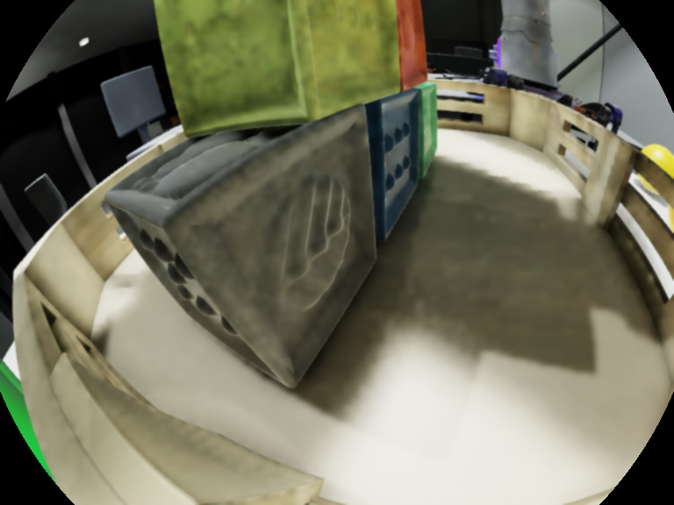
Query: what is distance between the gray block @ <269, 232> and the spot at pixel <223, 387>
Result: Approx. 5.2 cm
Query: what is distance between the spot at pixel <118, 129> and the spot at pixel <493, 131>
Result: Approx. 178.5 cm
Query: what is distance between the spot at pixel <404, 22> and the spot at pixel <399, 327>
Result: Approx. 12.1 cm
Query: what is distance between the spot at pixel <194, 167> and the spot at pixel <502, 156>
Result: Approx. 19.7 cm
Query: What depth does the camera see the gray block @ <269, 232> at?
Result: Approx. 4.3 cm
